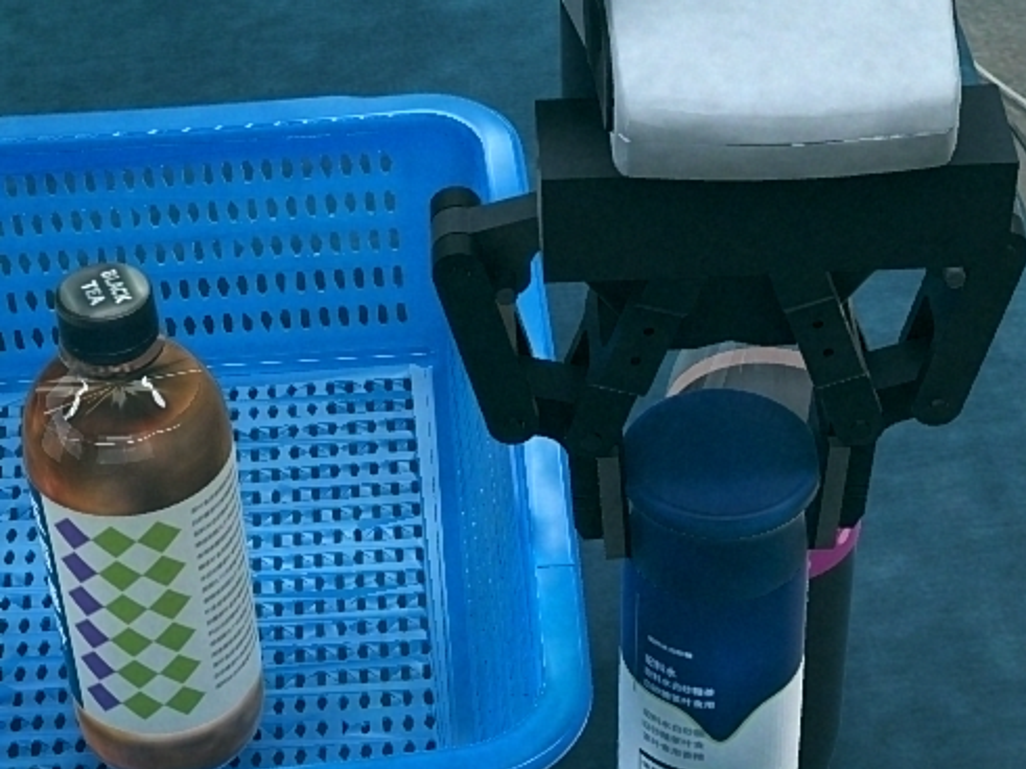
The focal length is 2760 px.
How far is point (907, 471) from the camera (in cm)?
106.3
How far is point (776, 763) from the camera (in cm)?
72.1
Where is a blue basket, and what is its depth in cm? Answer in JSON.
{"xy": [504, 527], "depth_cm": 92.8}
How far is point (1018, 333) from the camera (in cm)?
112.4
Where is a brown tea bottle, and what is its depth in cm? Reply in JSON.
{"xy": [124, 558], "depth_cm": 85.5}
